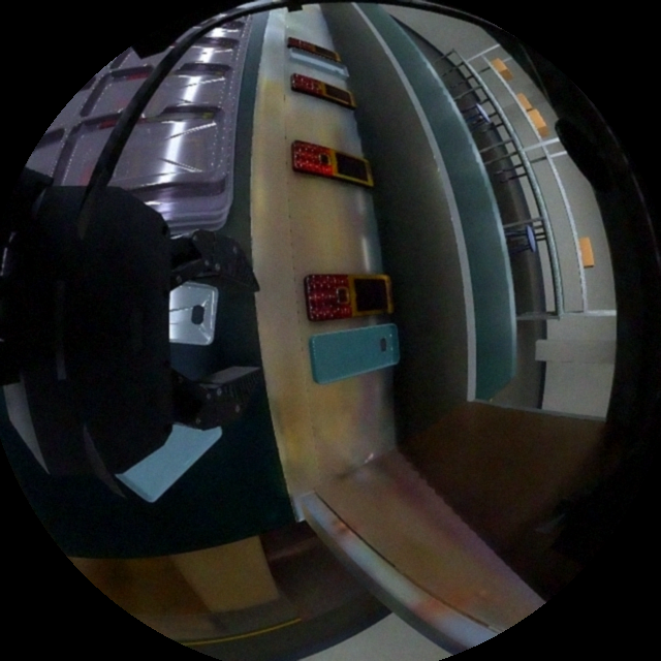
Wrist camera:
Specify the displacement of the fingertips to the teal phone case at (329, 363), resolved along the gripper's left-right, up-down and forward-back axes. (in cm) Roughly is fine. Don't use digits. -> Right by six centimetres, then down by four centimetres, then forward by nine centimetres
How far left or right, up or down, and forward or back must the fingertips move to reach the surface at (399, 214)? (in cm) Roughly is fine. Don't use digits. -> Right by eighteen centimetres, then up by twenty centimetres, then forward by eighteen centimetres
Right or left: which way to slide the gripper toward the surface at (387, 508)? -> Right
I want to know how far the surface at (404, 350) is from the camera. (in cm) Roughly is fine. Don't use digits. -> Thirty-six centimetres
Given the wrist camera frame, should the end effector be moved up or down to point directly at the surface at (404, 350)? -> Down
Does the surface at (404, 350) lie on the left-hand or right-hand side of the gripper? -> Right
